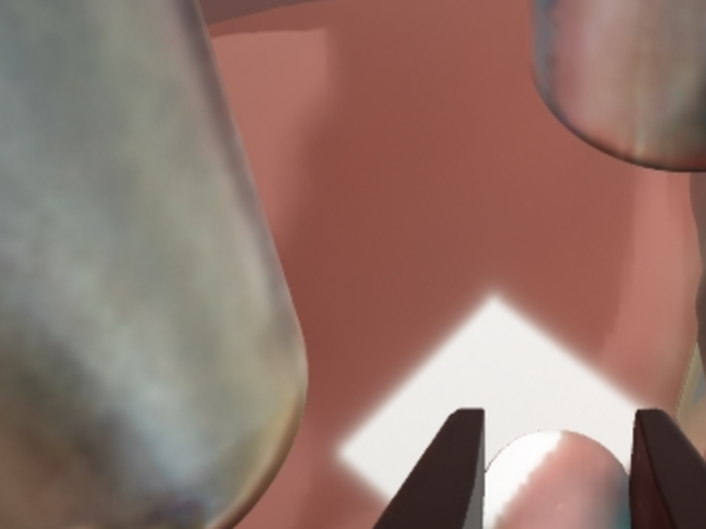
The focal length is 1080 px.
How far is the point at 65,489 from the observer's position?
0.492ft

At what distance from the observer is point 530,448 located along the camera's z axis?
0.376ft

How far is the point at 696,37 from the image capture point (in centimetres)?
17.8

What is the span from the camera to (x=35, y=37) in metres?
0.097

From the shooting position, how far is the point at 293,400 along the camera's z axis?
18.6 cm

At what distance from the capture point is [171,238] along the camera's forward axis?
12.9 centimetres

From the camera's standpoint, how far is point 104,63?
4.17 inches

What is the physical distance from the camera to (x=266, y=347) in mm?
167

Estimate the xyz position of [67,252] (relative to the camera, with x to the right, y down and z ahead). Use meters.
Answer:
(-0.027, -0.002, 0.117)

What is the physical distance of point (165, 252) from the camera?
130mm
